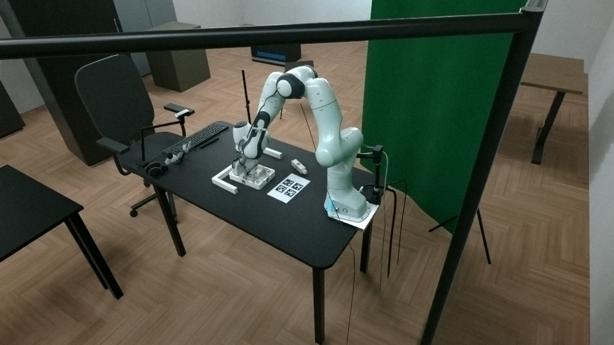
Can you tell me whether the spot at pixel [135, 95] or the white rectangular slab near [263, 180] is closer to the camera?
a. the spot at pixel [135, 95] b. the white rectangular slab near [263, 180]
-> b.
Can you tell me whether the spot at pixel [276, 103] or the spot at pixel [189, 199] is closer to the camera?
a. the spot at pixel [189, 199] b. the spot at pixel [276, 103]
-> b.
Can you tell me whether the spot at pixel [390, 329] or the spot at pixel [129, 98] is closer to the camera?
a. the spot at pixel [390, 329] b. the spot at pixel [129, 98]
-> a.
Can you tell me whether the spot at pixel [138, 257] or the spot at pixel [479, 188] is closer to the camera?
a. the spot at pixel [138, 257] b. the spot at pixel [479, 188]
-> b.
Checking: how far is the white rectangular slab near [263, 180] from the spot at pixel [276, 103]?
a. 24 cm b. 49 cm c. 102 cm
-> b.
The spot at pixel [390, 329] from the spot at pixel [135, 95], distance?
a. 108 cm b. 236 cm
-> b.
